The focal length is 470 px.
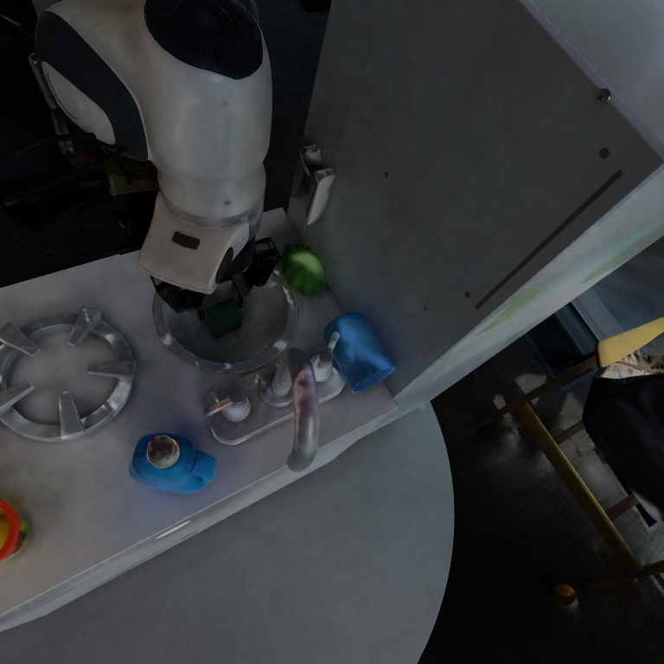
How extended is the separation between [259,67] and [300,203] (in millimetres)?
284

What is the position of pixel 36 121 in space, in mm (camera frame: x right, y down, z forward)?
(-633, -451, 1009)

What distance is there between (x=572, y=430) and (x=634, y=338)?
0.428 metres

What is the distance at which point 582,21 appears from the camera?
10.06 inches

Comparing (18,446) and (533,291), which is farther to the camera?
(18,446)

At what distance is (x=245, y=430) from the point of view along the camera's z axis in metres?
0.482

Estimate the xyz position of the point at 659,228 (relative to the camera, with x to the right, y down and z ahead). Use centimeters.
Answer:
(28.3, -8.9, 40.8)

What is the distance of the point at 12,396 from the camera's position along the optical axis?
438mm

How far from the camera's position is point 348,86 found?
0.406 meters

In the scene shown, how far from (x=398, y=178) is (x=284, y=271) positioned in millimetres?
209

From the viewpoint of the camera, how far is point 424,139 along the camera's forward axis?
35.0 centimetres

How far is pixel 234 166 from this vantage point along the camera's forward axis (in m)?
0.334

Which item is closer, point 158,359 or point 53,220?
point 158,359

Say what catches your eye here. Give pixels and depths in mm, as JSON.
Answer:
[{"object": "blue cup", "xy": [350, 354], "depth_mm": 501}, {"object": "green block", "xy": [227, 318], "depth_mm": 574}, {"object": "blue bottle", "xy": [190, 479], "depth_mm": 418}, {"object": "chair", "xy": [623, 414], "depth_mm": 1364}]

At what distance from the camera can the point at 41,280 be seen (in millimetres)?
517

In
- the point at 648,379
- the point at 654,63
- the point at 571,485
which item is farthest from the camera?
the point at 571,485

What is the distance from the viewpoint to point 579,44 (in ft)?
0.803

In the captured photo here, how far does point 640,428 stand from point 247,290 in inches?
50.23
